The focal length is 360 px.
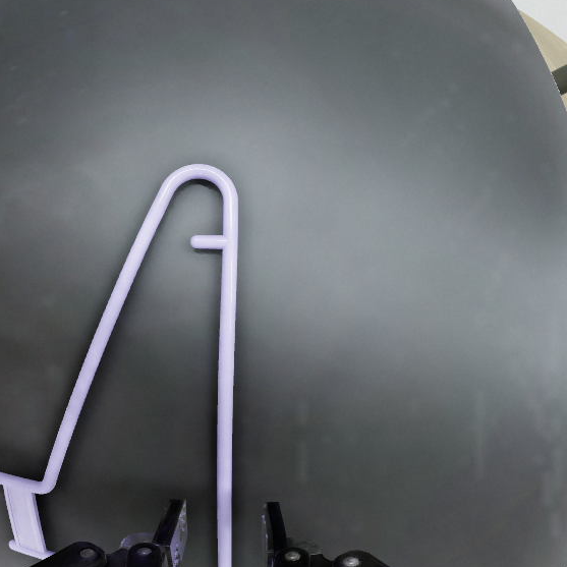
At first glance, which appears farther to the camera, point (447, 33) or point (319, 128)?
point (447, 33)

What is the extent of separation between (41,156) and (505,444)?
0.320 m

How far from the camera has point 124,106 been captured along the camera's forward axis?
0.164m

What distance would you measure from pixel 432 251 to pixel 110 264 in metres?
0.163

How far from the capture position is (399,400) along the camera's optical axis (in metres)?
0.168

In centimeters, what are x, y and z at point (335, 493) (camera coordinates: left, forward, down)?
(-2.9, 16.0, 10.7)

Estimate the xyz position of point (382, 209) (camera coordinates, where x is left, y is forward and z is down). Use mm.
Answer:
(-51, 175, -37)

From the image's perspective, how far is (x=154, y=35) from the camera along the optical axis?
170mm

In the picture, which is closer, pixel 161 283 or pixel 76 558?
pixel 76 558

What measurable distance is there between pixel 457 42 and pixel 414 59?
0.174 ft

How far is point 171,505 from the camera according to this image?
124 millimetres

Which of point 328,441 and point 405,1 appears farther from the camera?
point 405,1

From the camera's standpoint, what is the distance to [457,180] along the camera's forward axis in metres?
0.183

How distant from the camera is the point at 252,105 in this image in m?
0.172

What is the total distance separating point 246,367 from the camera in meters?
0.160

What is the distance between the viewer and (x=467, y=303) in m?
0.177

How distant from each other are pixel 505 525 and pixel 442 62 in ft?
1.026
